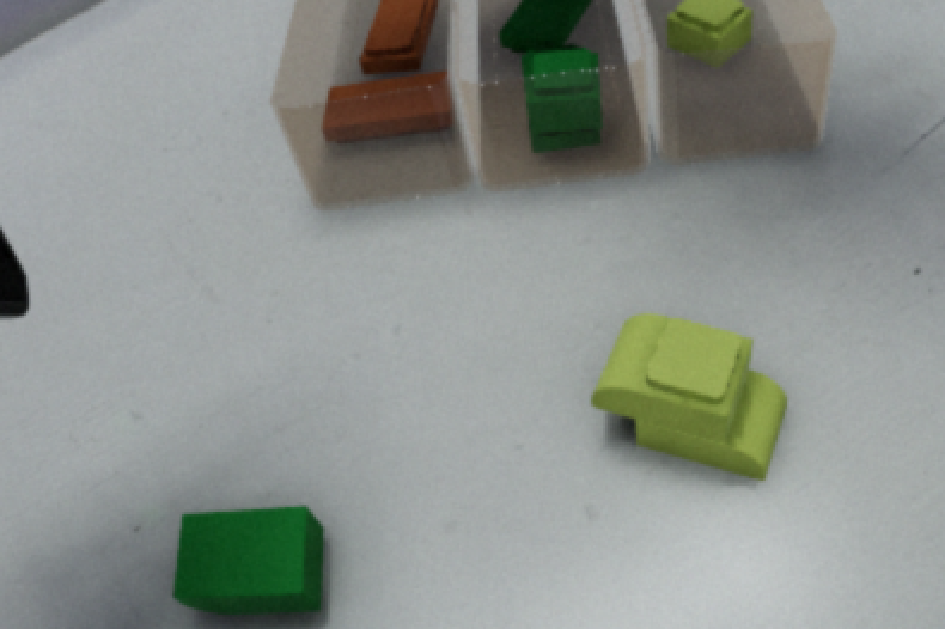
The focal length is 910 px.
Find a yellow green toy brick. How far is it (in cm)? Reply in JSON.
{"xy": [661, 369], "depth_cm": 29.2}
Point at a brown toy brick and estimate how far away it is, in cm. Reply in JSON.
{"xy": [398, 10], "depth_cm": 47.5}
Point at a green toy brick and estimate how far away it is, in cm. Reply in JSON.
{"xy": [529, 25], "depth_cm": 45.7}
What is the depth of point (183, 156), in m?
0.446
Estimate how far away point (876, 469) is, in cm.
30.8
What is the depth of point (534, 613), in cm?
28.7
